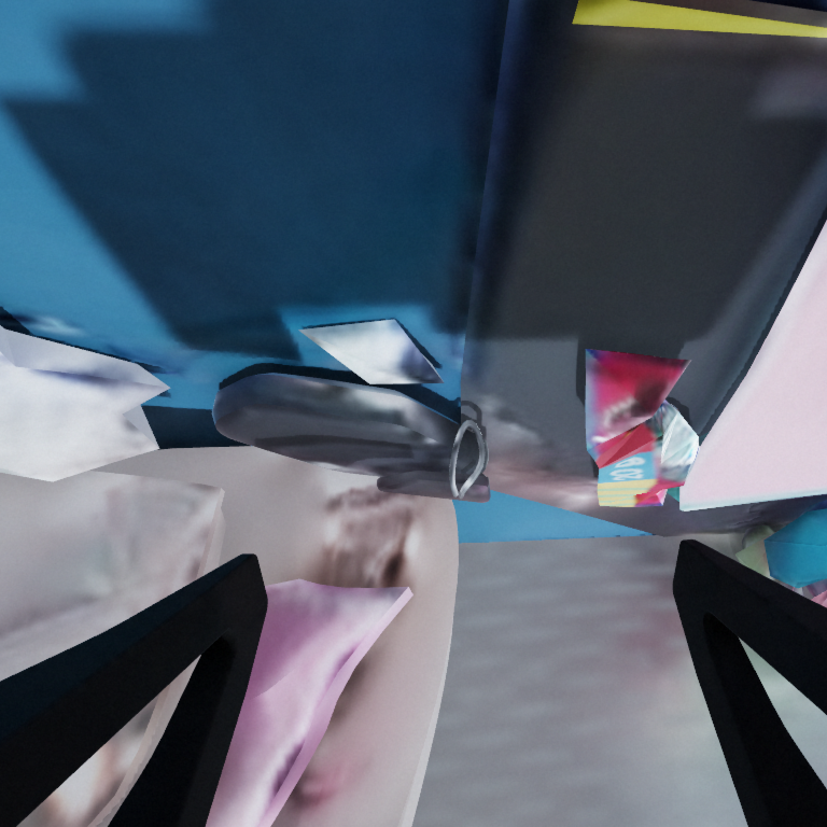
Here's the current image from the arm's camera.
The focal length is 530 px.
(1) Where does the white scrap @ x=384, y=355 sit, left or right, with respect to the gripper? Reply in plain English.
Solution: That's left.
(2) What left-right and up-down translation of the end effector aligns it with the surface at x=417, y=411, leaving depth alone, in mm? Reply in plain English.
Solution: That's 16 millimeters left and 8 millimeters up.
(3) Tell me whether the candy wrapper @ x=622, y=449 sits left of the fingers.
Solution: No.
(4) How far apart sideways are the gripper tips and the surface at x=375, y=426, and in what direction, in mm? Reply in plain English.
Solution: It comes to 28 millimeters left.
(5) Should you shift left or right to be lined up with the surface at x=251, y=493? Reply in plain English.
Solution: That's left.
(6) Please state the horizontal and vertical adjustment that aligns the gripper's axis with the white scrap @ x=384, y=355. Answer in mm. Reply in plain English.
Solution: The gripper should go 23 millimeters left and 30 millimeters up.
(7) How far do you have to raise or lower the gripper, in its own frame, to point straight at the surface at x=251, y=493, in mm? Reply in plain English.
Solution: In the gripper frame, the vertical correction needed to align with the surface at x=251, y=493 is 29 millimeters down.
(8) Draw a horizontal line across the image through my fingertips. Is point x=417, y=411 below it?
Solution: No.
